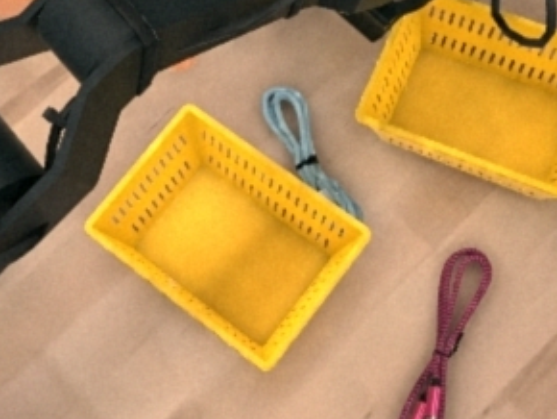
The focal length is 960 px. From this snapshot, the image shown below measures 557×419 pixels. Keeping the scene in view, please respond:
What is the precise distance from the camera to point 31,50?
42.2 centimetres

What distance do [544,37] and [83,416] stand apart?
14.79 inches

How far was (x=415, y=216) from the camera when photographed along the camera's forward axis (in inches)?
26.71

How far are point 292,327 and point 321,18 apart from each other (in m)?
0.25

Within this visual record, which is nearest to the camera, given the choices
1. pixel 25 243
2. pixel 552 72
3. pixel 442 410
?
pixel 25 243

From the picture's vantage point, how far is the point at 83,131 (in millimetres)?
387

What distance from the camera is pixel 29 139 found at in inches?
27.59

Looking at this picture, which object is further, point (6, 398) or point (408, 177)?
point (408, 177)

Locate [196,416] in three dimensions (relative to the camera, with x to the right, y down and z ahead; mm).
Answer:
(-54, 136, 640)

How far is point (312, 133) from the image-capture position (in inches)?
27.49

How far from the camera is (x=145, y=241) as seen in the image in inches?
26.54

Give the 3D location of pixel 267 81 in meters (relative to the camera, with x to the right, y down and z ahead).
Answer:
(-0.008, -0.095, 0.711)

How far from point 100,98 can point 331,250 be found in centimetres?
30.0

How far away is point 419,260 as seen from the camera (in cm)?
66.9

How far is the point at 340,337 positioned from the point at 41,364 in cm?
20.4

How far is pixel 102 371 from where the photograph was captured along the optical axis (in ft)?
2.13

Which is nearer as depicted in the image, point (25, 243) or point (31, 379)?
point (25, 243)
